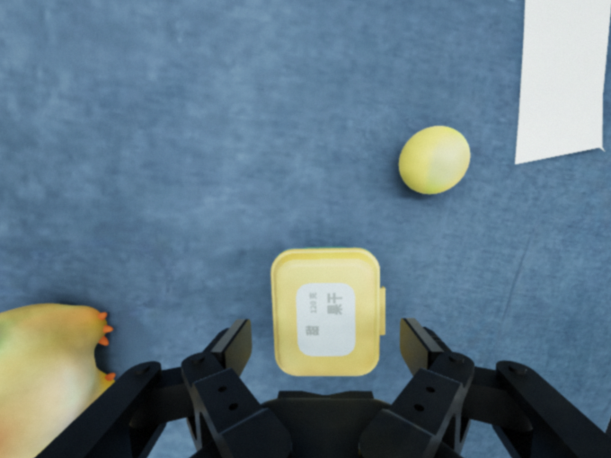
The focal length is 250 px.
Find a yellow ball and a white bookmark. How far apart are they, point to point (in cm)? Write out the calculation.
Yellow ball: at (430, 148), depth ≈ 17.2 cm
White bookmark: at (552, 1), depth ≈ 19.8 cm
Gap across the image ≈ 16.7 cm
Depth gap = 19.8 - 17.2 = 2.6 cm
Total distance = sqrt(gap across the image^2 + depth gap^2) = sqrt(16.7^2 + 2.6^2) = 16.9 cm
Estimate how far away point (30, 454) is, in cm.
19.2
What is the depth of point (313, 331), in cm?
16.3
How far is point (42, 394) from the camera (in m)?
0.186
